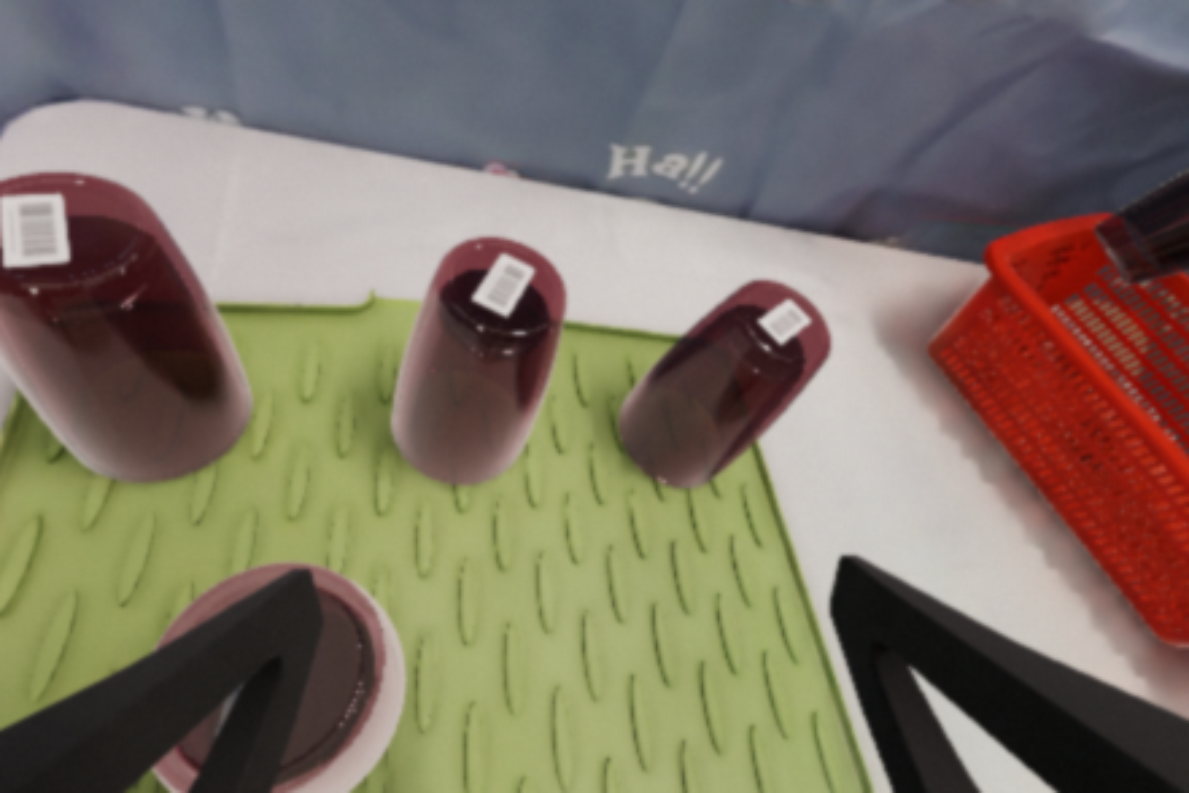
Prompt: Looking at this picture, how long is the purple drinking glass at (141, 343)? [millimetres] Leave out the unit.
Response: 130

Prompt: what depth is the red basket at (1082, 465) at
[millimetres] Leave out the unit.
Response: 423

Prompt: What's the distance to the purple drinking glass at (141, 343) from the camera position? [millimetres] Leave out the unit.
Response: 197

